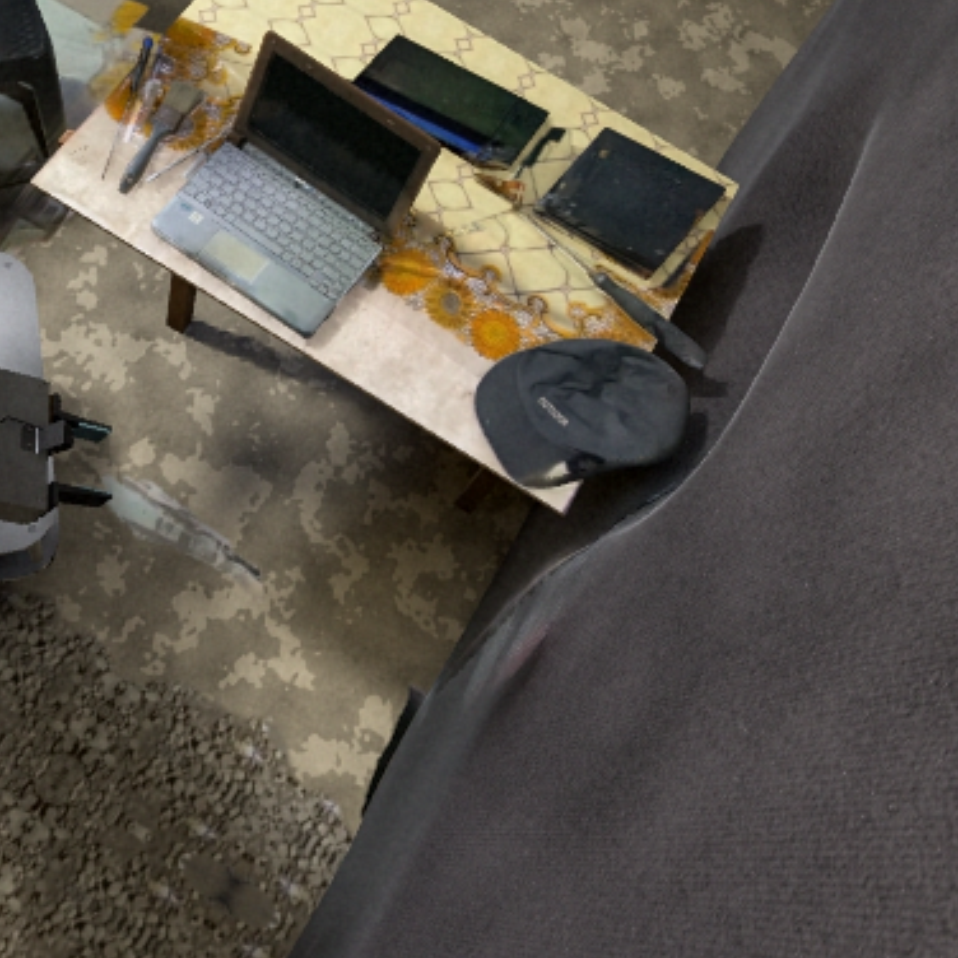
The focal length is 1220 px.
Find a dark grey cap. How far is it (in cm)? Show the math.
Position in the image: (546, 439)
Opposite edges: (567, 338), (598, 473)
Size in pixels = sqrt((598 - 567)**2 + (473 - 338)**2) = 139 px
Real size ~ 18.8 cm
Distance from the camera = focal length * real size / size in pixels = 1220 * 18.8 / 139 = 165.0 cm
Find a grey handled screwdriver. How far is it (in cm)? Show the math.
Position in the image: (676, 340)
Opposite edges: (520, 213), (705, 365)
Size in pixels = sqrt((705 - 520)**2 + (365 - 213)**2) = 239 px
Real size ~ 33.1 cm
Distance from the camera = focal length * real size / size in pixels = 1220 * 33.1 / 239 = 169.0 cm
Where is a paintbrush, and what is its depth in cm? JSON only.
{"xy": [187, 103], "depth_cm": 169.3}
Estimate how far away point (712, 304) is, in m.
1.876
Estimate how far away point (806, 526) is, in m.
0.992
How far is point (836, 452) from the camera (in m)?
1.022
